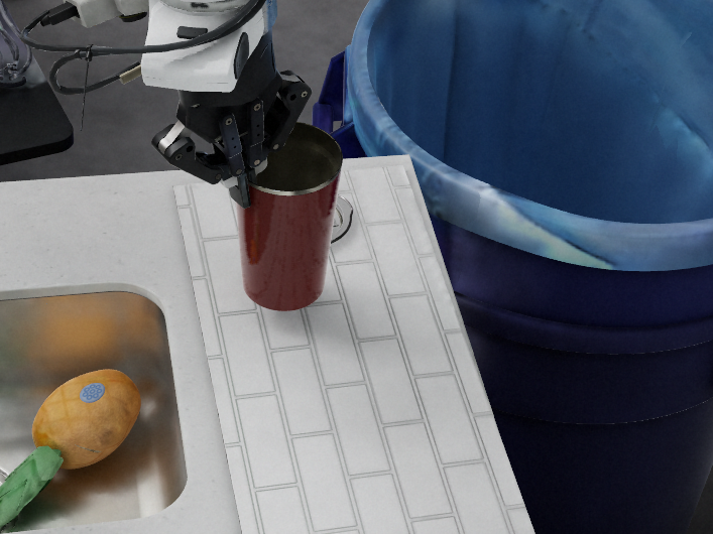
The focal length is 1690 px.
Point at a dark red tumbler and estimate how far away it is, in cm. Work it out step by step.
Location: (284, 280)
Endpoints: (236, 208), (333, 223)
Size in the image = sqrt((333 - 236)**2 + (223 - 208)**2) = 98 px
True size ~ 7.9 cm
Depth = focal length * true size / size in the image = 1690 * 7.9 / 98 = 136.2 cm
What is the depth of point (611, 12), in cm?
207.0
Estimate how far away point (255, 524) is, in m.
1.27
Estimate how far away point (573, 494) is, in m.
1.93
